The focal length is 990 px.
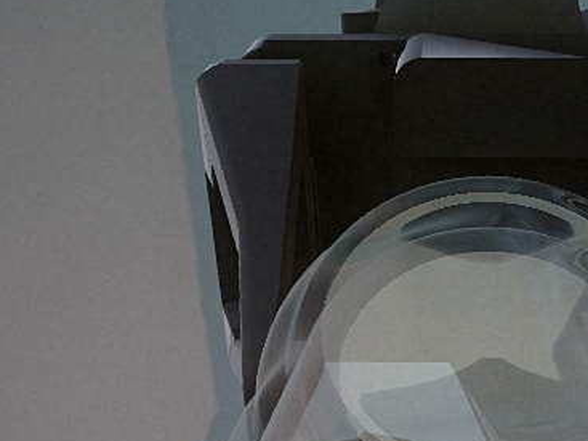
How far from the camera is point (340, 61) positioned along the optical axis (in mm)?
218

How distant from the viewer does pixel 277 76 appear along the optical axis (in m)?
0.191

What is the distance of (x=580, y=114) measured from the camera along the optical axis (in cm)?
19.2

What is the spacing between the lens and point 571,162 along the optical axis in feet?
0.716

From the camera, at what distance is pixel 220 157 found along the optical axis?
17.7cm

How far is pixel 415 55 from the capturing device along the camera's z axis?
19.6 cm

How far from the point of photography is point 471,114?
0.643 feet

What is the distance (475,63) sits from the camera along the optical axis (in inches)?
7.56

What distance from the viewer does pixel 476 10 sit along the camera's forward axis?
0.705ft
